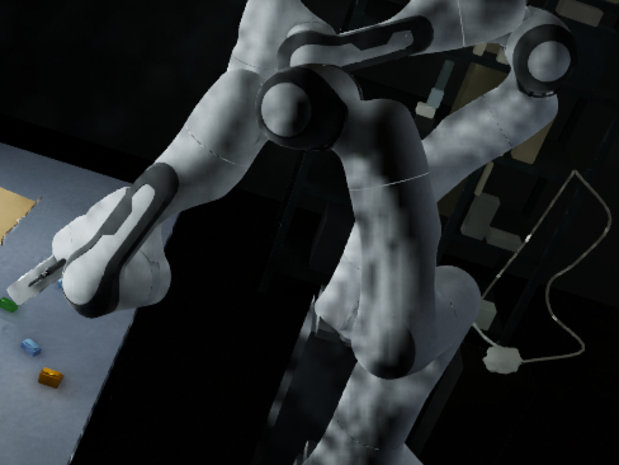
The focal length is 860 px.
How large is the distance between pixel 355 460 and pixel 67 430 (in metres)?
0.432

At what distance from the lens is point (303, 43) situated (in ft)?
4.621

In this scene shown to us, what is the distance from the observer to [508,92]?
151.7 centimetres

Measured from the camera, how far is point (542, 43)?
1405 millimetres

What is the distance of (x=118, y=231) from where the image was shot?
119.1 centimetres

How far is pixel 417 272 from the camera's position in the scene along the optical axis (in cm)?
110.5

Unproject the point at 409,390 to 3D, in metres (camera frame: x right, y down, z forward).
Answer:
(0.138, 0.220, 1.199)

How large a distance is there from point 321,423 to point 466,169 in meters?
0.633

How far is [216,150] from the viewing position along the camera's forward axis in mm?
1175

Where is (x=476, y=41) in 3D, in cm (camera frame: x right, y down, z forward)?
(28.2, -32.4, 147.5)

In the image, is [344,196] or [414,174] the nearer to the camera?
[414,174]

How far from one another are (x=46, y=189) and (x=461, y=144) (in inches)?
35.64

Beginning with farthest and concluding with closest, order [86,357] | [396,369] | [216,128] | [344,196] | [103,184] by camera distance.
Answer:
[344,196]
[103,184]
[86,357]
[216,128]
[396,369]

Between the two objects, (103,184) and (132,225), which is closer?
(132,225)

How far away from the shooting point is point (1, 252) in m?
1.607

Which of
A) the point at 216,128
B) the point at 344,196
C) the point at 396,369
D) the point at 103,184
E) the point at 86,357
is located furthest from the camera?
the point at 344,196

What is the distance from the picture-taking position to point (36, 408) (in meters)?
1.287

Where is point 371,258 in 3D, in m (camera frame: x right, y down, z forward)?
(0.081, 0.034, 1.130)

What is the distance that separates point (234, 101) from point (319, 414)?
2.846 ft

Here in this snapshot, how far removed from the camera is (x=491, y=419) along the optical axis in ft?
7.469

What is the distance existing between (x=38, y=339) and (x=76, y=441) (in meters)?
0.239

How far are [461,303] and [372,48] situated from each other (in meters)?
0.480

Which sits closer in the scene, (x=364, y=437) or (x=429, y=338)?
(x=429, y=338)
